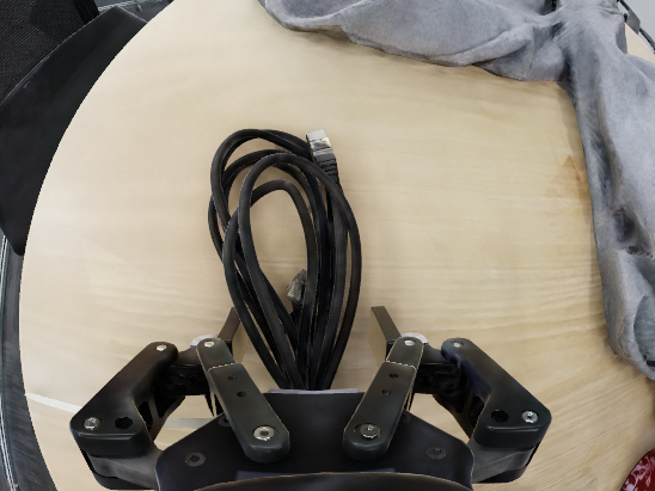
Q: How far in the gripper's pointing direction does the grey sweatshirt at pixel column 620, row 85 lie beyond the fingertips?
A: 15 millimetres
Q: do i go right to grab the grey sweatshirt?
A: yes
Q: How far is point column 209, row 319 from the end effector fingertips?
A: 57 millimetres
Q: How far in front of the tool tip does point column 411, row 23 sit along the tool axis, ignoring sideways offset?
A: 57 millimetres
